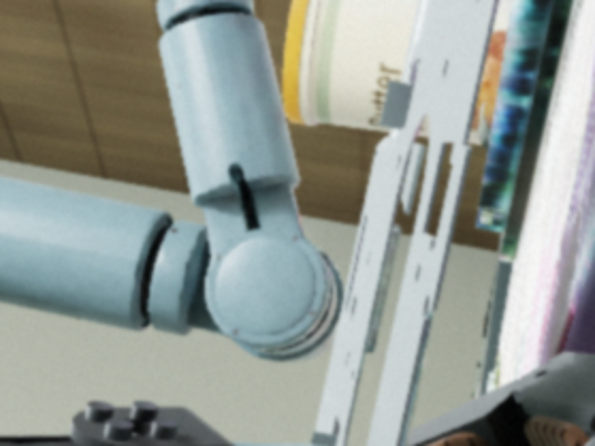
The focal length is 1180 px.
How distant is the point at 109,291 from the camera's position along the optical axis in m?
0.757

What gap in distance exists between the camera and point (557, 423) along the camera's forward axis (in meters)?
0.162

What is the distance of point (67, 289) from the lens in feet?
2.503

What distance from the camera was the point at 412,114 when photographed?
0.219m

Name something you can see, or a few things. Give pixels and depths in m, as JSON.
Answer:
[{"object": "grey keyboard assembly", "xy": [534, 7], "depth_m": 0.419}]

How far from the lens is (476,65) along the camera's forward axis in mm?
155

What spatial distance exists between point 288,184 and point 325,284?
2.57 inches

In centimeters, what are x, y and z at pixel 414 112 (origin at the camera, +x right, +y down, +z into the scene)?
(2.2, -2.0, 21.6)

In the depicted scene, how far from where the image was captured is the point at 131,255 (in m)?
0.754

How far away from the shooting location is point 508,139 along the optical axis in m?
0.497

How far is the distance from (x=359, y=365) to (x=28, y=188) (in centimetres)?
59.9

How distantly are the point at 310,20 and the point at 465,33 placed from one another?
2.842 feet

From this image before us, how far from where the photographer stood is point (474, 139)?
107.2 cm

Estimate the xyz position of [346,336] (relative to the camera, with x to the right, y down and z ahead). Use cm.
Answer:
(1.1, 2.5, 25.7)
